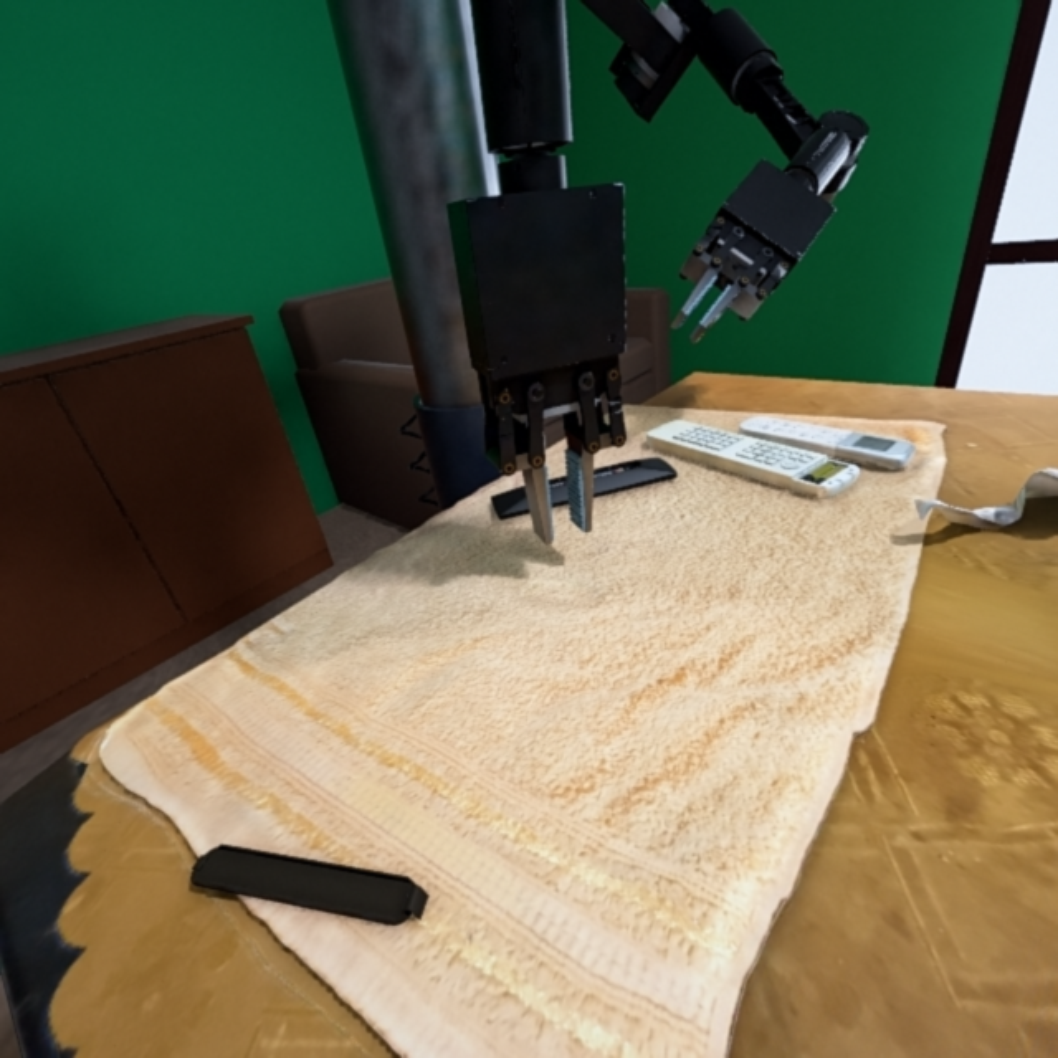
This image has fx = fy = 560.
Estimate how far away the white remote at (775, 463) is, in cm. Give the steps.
Physical size: about 21.1 cm
Endpoints: (653, 428), (851, 485)
Size in pixels = sqrt((851 - 653)^2 + (485 - 428)^2) = 206 px
Distance from the camera = focal length * physical size / size in pixels = 560 * 21.1 / 206 = 57.4 cm
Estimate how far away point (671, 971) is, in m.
0.202
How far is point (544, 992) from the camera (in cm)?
20.2
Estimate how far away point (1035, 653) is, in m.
0.307
